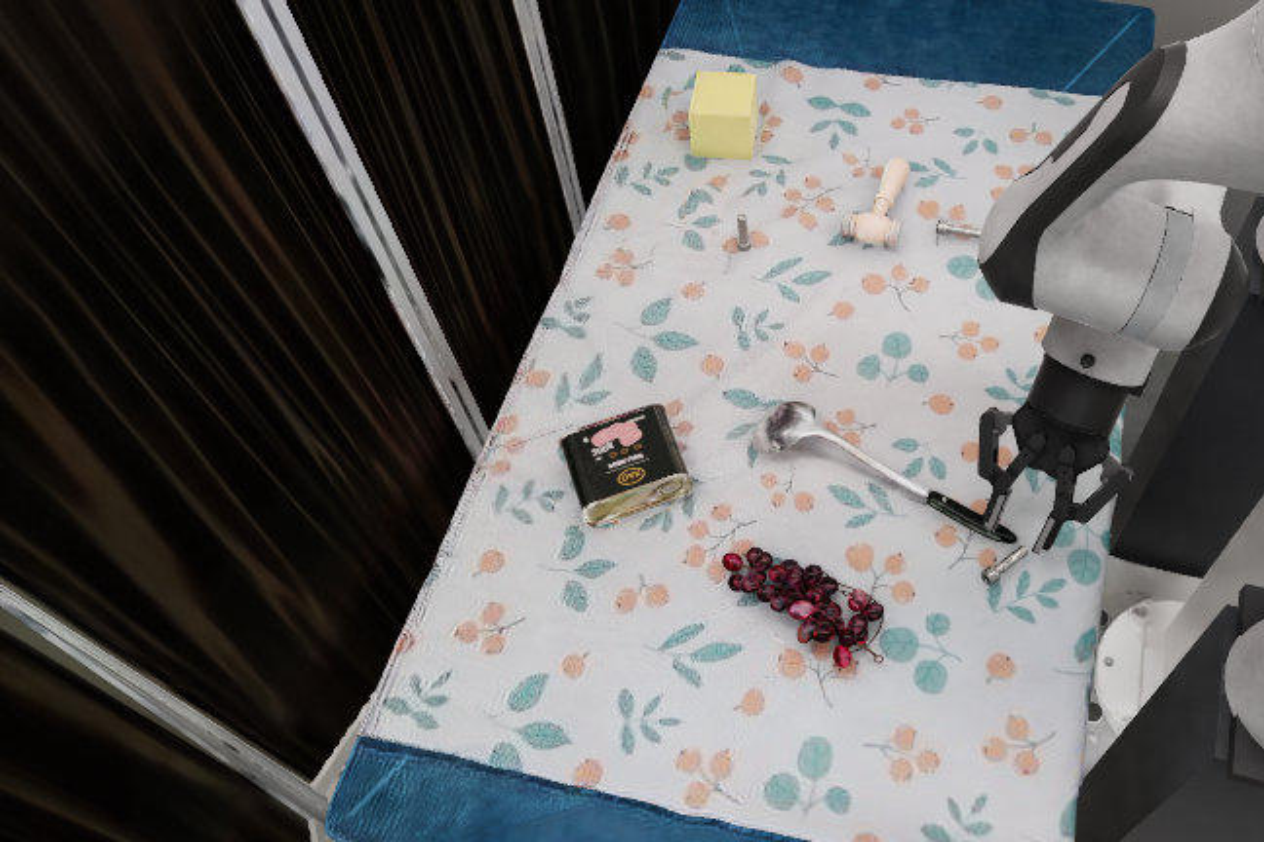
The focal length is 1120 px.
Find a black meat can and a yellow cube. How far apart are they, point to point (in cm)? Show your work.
Black meat can: pixel (650, 476), depth: about 103.6 cm
Yellow cube: pixel (714, 137), depth: about 127.5 cm
Gap across the image: about 38.0 cm
Depth gap = 127.5 - 103.6 = 23.9 cm
Straight-line distance = sqrt(gap across the image^2 + depth gap^2) = sqrt(38.0^2 + 23.9^2) = 44.9 cm
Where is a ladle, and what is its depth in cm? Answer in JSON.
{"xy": [781, 425], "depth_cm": 105.8}
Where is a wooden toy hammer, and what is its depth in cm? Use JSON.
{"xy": [874, 232], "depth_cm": 119.8}
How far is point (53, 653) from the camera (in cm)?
100.9
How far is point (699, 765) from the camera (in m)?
0.93
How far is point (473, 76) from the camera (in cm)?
143.2
